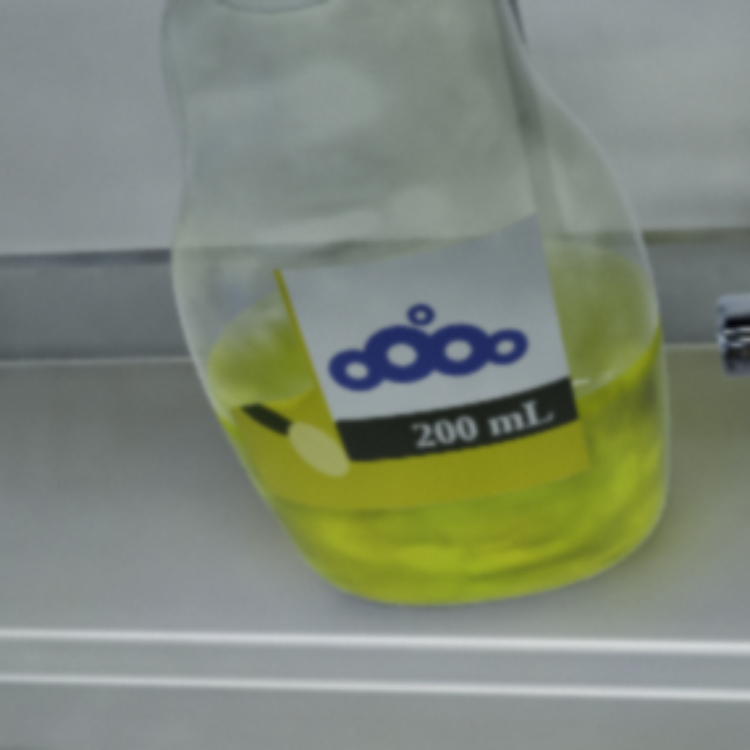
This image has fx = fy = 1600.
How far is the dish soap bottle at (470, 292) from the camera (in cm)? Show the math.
Actual size ≈ 7.4 cm
Opposite edges: (178, 311), (652, 281)
Apparent size = √((652 - 178)² + (311 - 281)²) = 475 px
Distance = focal length · actual size / apparent size = 1600 · 7.4 / 475 = 24.9 cm
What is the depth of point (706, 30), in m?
0.309
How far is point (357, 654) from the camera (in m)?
0.301
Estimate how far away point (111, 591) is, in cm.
31.8
